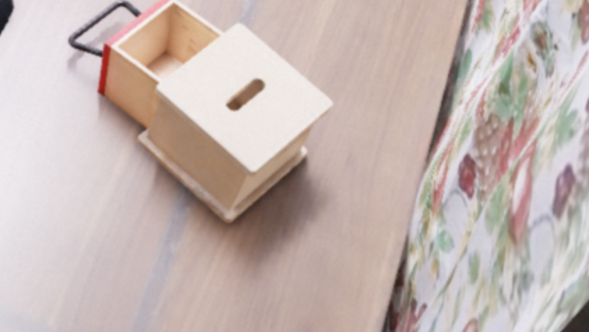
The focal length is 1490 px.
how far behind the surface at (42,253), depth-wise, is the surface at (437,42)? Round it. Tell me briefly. By about 0.3 m.
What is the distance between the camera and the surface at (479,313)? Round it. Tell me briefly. Estimated at 1.3 m.
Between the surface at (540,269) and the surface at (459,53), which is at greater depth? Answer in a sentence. The surface at (459,53) is more distant.
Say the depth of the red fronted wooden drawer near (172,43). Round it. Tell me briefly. Roughly 1.8 m.
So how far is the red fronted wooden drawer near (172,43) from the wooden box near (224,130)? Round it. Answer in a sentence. I get 0.2 m.
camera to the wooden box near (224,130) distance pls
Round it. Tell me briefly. About 1.7 m.
